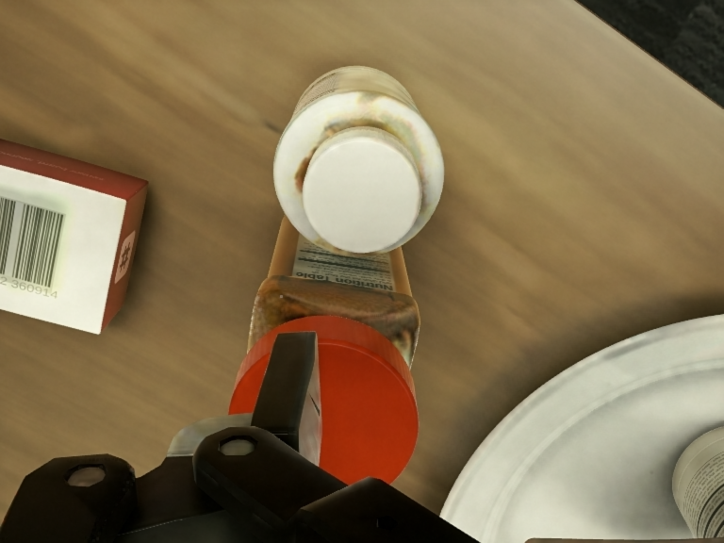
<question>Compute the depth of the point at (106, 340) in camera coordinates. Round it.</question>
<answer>approx. 31 centimeters</answer>
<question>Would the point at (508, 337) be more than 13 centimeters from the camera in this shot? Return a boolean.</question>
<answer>true</answer>
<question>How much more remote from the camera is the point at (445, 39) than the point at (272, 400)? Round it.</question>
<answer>approx. 14 centimeters</answer>
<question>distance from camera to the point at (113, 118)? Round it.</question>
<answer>approx. 28 centimeters</answer>
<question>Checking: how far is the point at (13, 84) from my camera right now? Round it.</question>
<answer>approx. 28 centimeters</answer>
